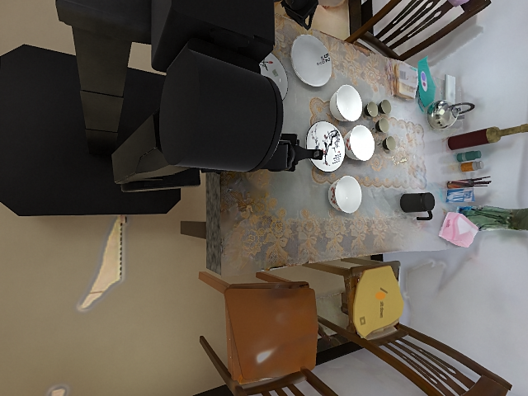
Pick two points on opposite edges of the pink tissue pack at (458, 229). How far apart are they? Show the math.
Actual size ≈ 14.2 cm
Edges: (452, 243), (465, 217)
Size in the image = √((465 − 452)² + (243 − 217)²) = 29 px
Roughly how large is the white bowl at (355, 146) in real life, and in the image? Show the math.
Actual size ≈ 12.8 cm
Edges: (358, 125), (358, 159)
Size in the image = 159 − 125 = 34 px
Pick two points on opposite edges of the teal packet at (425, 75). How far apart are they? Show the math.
Actual size ≈ 22.6 cm
Edges: (424, 57), (429, 104)
Size in the image = √((429 − 424)² + (104 − 57)²) = 47 px
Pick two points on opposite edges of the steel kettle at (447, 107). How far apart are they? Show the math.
Actual size ≈ 11.2 cm
Edges: (444, 99), (454, 121)
Size in the image = √((454 − 444)² + (121 − 99)²) = 24 px
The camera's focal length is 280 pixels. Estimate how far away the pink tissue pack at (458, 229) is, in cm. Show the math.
Distance from the camera = focal length × actual size / size in the image = 280 × 14.2 / 29 = 137.1 cm
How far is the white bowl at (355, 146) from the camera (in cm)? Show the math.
Distance from the camera = focal length × actual size / size in the image = 280 × 12.8 / 34 = 105.4 cm
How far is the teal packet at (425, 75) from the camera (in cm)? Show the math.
Distance from the camera = focal length × actual size / size in the image = 280 × 22.6 / 47 = 134.6 cm
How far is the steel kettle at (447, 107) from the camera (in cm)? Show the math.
Distance from the camera = focal length × actual size / size in the image = 280 × 11.2 / 24 = 130.7 cm
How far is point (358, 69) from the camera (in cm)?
114.0
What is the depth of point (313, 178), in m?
0.987
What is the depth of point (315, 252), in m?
0.971
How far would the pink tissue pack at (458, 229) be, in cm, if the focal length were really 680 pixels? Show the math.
Distance from the camera = focal length × actual size / size in the image = 680 × 14.2 / 29 = 333.0 cm
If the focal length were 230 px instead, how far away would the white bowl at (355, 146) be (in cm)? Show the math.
Distance from the camera = focal length × actual size / size in the image = 230 × 12.8 / 34 = 86.6 cm
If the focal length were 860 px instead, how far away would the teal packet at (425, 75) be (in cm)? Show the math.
Distance from the camera = focal length × actual size / size in the image = 860 × 22.6 / 47 = 413.5 cm
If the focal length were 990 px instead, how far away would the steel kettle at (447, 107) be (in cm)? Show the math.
Distance from the camera = focal length × actual size / size in the image = 990 × 11.2 / 24 = 462.0 cm
